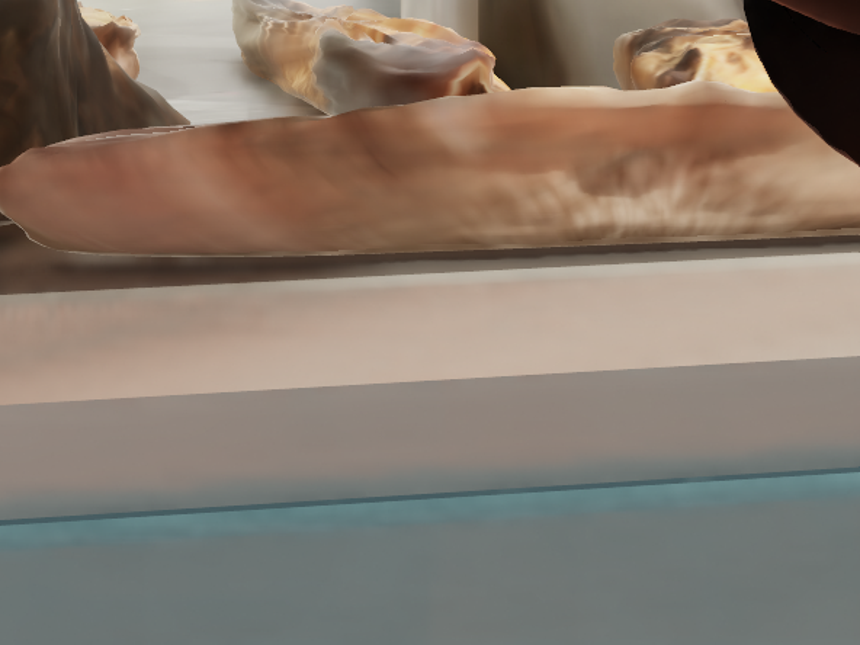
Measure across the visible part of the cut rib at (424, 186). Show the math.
Physical span ≈ 3.8 cm
Endpoints: (421, 102), (427, 251)
Apparent span = sqrt((427 - 421)^2 + (251 - 102)^2) = 149 px
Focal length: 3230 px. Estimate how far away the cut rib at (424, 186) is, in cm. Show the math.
Distance = focal length * physical span / apparent span = 3230 * 3.8 / 149 = 82.4 cm
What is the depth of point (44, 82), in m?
0.847
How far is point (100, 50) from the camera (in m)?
0.904
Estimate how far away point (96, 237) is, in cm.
79.5
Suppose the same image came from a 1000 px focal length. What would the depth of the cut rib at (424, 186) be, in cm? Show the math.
Distance = focal length * physical span / apparent span = 1000 * 3.8 / 149 = 25.5 cm
